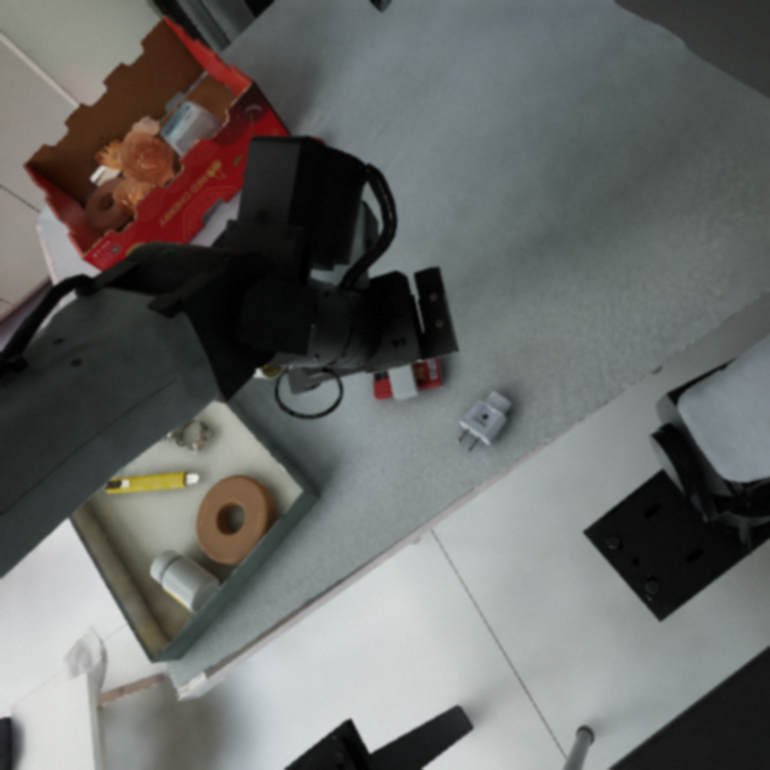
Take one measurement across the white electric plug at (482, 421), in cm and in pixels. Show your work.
True size ≈ 3.2 cm
Edges: (468, 412), (497, 431)
Apparent size = √((497 - 468)² + (431 - 412)²) = 35 px
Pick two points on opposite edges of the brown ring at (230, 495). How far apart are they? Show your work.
True size ≈ 8.9 cm
Edges: (203, 551), (262, 482)
Apparent size = √((262 - 203)² + (551 - 482)²) = 91 px
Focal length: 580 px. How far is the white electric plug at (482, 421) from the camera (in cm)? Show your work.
Distance from the camera = focal length × true size / apparent size = 580 × 3.2 / 35 = 53.0 cm
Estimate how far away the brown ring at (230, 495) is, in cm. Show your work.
Distance from the camera = focal length × true size / apparent size = 580 × 8.9 / 91 = 56.7 cm
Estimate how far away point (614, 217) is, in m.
0.554
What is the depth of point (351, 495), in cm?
56.1
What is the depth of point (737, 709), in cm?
48.8
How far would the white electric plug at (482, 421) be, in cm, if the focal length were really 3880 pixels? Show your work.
Distance from the camera = focal length × true size / apparent size = 3880 × 3.2 / 35 = 354.7 cm
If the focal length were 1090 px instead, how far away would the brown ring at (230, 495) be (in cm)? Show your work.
Distance from the camera = focal length × true size / apparent size = 1090 × 8.9 / 91 = 106.6 cm
